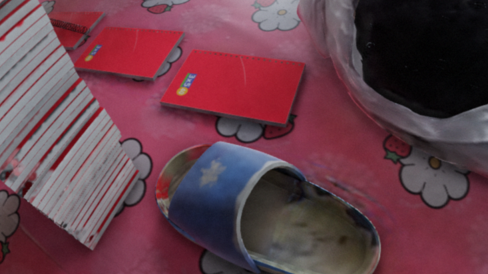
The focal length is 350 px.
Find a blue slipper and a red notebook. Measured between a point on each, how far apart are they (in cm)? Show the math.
Blue slipper: pixel (262, 189), depth ≈ 26.0 cm
Red notebook: pixel (254, 101), depth ≈ 32.7 cm
Difference across the image ≈ 6.8 cm
Depth difference = 32.7 - 26.0 = 6.7 cm
Straight-line distance = sqrt(difference across the image^2 + depth difference^2) = sqrt(6.8^2 + 6.7^2) = 9.5 cm
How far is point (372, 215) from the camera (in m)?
0.25
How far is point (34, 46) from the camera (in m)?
0.15
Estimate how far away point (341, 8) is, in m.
0.33
